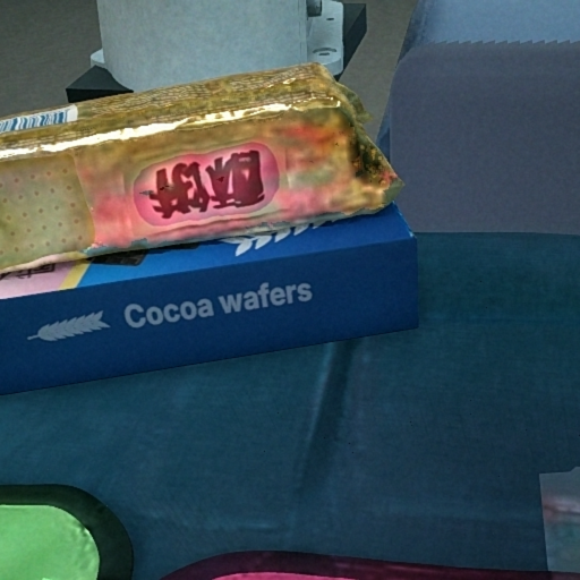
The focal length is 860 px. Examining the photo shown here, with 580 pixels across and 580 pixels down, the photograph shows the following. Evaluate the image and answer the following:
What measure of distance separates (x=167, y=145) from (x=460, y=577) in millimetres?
184

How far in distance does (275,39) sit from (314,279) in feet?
0.879

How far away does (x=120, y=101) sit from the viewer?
0.351 meters

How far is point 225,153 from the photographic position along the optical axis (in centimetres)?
33.0

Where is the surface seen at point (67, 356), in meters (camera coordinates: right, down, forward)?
(-0.089, 0.026, 0.343)

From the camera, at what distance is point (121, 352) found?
0.347 m

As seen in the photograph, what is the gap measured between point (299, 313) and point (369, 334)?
0.111ft

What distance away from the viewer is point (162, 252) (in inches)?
13.55

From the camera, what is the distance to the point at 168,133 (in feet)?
1.062

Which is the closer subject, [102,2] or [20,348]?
[20,348]

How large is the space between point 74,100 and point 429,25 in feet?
0.845

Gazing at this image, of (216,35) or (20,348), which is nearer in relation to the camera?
(20,348)

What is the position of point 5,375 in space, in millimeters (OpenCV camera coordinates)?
(-114, 34, 344)

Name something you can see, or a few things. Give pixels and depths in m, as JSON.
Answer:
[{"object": "gold biscuit pack", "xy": [67, 161], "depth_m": 0.320}]

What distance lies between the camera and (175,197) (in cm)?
33.3

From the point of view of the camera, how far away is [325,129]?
335 millimetres

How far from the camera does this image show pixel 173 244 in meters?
0.343

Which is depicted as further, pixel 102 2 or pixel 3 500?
pixel 102 2
